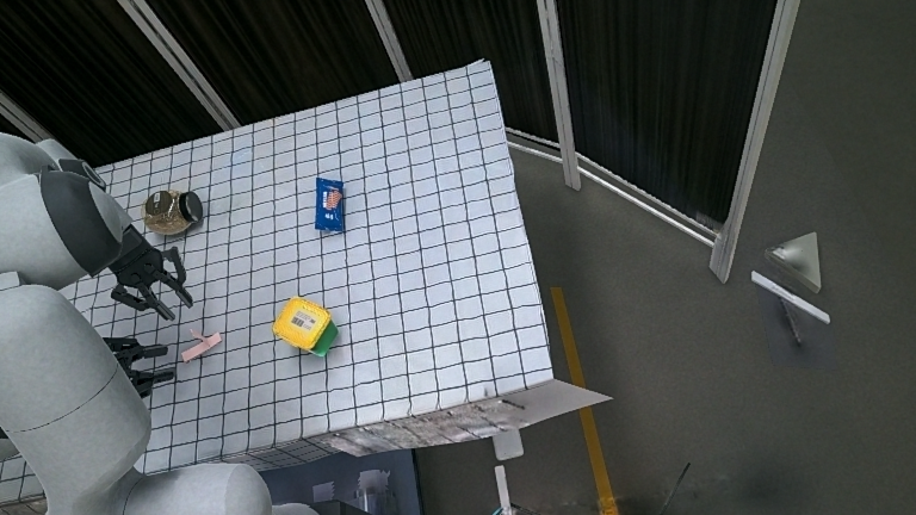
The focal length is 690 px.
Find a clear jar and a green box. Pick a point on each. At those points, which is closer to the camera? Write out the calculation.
Clear jar: at (155, 217), depth ≈ 133.4 cm
Green box: at (323, 347), depth ≈ 117.5 cm
Comparison: 117.5 < 133.4
Closer: green box
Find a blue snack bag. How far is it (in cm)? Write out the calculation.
Position in the image: (325, 191)
Edges: (329, 180), (329, 230)
Apparent size = 230 - 180 = 50 px
Actual size ≈ 10.0 cm
Distance from the camera = focal length × actual size / apparent size = 690 × 10.0 / 50 = 138.0 cm
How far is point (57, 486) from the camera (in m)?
0.65
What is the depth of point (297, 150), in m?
1.42
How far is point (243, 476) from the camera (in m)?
0.73
